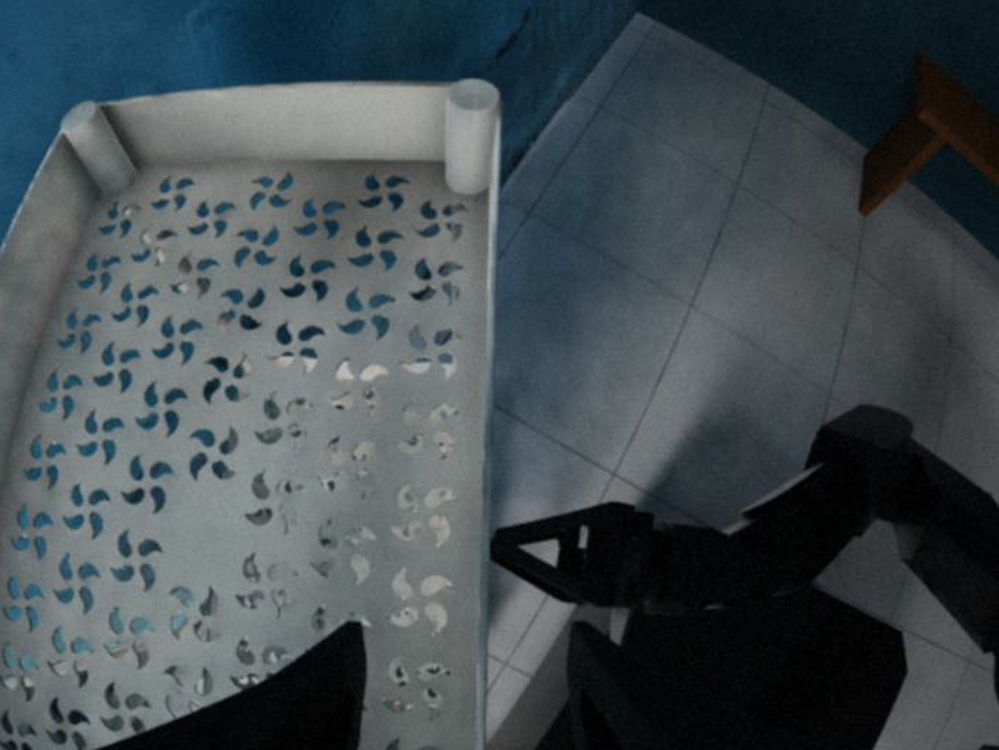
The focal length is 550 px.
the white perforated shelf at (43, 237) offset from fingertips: 175 millimetres to the left, 88 millimetres up, 93 millimetres forward
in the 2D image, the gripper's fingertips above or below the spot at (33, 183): below
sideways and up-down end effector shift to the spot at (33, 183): 173 millimetres to the left, 110 millimetres up
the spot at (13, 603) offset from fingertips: 166 millimetres to the left, 42 millimetres down, 29 millimetres forward
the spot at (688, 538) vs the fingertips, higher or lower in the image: higher
